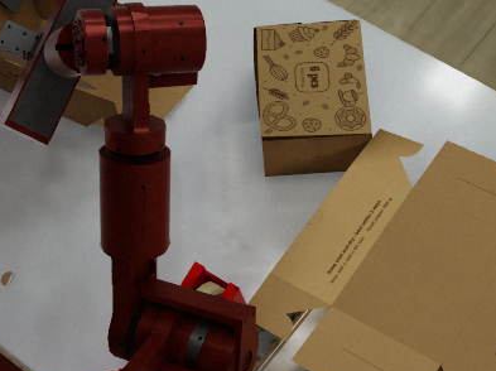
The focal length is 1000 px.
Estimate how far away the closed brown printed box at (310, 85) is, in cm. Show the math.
Physical span ≈ 17.8 cm
Edges: (305, 23), (319, 172)
Apparent span = √((319 − 305)² + (172 − 23)²) = 150 px
Depth = focal length × physical span / apparent span = 1000 × 17.8 / 150 = 118.7 cm
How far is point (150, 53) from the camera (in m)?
0.77
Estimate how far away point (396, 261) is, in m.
1.02
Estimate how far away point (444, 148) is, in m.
1.08
